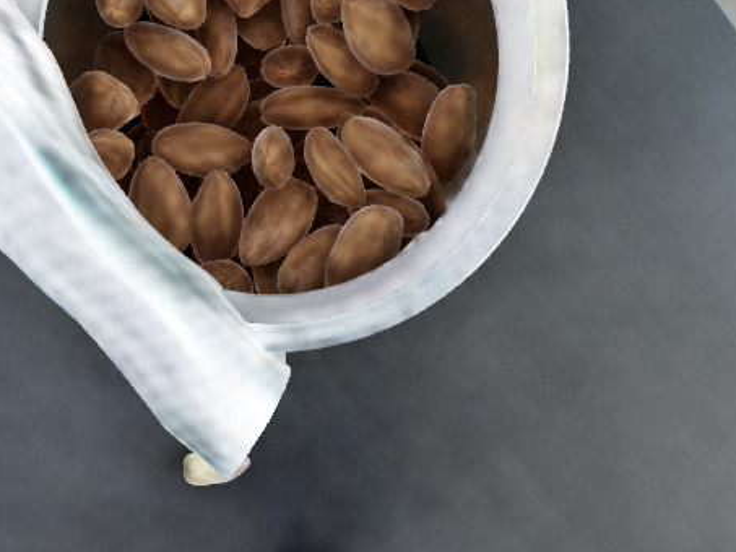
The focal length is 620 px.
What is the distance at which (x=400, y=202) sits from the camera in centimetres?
11.6

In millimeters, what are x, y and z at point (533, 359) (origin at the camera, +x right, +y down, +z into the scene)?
(41, 22, 163)

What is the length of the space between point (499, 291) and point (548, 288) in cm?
1.2

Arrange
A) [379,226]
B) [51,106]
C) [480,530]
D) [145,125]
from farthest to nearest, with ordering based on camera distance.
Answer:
[480,530]
[145,125]
[379,226]
[51,106]

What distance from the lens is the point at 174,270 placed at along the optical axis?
83 millimetres

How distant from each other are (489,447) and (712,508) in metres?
0.06

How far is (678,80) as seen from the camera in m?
0.17

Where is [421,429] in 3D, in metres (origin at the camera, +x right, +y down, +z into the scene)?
(0.013, 0.040, 0.160)

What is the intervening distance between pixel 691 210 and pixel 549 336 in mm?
46

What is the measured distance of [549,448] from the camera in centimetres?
16.5

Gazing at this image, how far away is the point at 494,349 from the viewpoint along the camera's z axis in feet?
0.53

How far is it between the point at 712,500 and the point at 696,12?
12.2 cm

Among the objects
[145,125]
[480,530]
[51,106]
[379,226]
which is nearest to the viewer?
[51,106]

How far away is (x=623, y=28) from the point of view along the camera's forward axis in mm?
163

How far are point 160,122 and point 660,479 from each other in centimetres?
15.3

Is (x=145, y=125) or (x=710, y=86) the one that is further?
(x=710, y=86)

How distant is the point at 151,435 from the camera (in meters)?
0.15

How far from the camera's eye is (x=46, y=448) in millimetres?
146

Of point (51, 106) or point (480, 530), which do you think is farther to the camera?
point (480, 530)

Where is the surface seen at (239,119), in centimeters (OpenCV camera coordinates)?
(-2.8, -3.3, 13.0)

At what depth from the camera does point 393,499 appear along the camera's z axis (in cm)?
16.0

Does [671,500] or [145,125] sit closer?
[145,125]

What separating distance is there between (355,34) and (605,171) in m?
0.08
